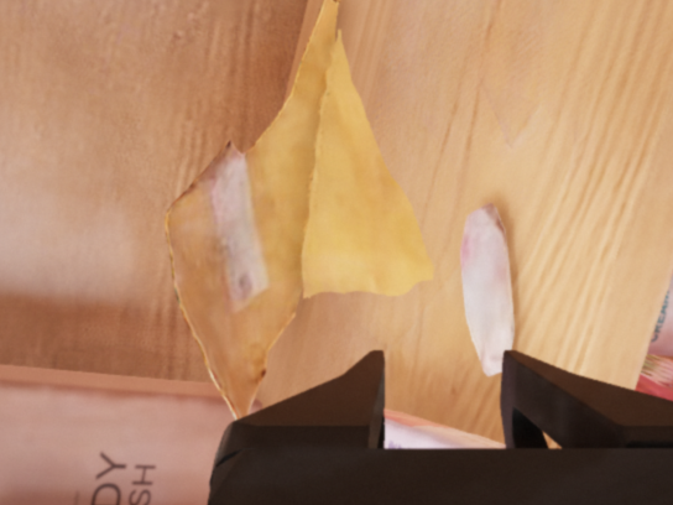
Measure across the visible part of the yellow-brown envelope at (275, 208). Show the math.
Real size ≈ 9.2 cm
Opposite edges: (168, 247), (388, 169)
Size in the image = √((388 − 168)² + (247 − 169)²) = 233 px
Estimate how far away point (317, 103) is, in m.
0.402
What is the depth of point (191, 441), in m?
0.402
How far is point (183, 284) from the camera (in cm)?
33.7
